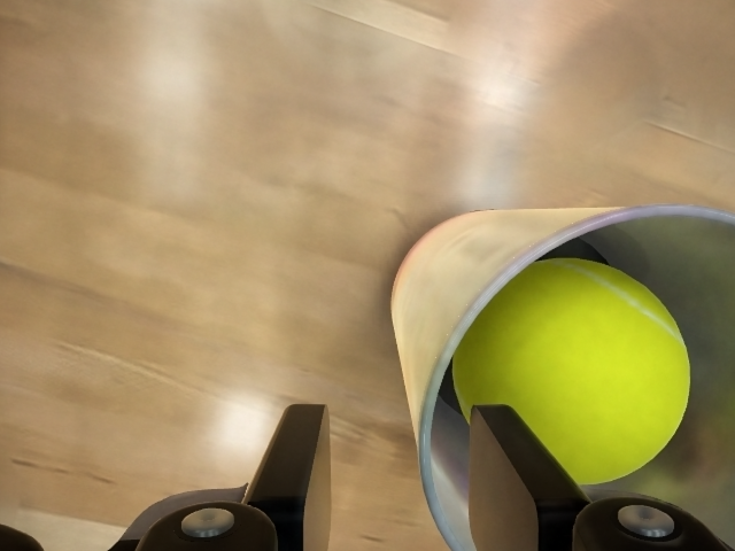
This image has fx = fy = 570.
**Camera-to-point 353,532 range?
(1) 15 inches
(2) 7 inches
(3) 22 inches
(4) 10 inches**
4

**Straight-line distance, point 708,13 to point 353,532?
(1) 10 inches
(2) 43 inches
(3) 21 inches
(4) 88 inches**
1

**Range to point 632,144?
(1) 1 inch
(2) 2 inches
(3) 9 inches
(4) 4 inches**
3

